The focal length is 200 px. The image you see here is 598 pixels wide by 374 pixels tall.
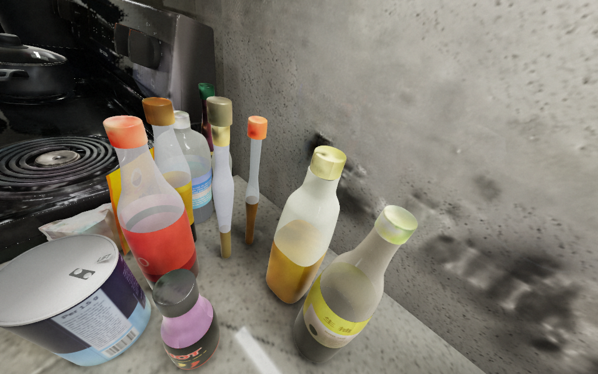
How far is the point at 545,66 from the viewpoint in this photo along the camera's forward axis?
6.63 inches

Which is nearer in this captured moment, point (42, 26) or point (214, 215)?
point (214, 215)

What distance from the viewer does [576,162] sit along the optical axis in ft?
0.578

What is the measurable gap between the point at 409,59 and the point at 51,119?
0.835m

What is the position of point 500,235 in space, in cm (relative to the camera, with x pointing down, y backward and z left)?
(5.7, -23.0, -23.7)

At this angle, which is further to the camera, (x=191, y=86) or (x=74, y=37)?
(x=74, y=37)

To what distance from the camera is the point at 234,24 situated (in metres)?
0.374

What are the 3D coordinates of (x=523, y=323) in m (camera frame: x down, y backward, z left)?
(0.172, -0.248, -0.283)

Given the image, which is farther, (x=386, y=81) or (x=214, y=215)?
(x=214, y=215)

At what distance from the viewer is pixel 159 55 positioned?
34.8 centimetres

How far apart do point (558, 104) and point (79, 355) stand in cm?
52.3

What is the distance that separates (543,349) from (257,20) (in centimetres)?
62.3

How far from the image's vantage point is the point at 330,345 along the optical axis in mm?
223

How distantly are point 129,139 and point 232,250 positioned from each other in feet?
0.881

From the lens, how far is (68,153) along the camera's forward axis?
0.414 meters

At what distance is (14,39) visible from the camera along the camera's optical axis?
1.753 ft

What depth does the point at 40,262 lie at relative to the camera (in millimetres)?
186
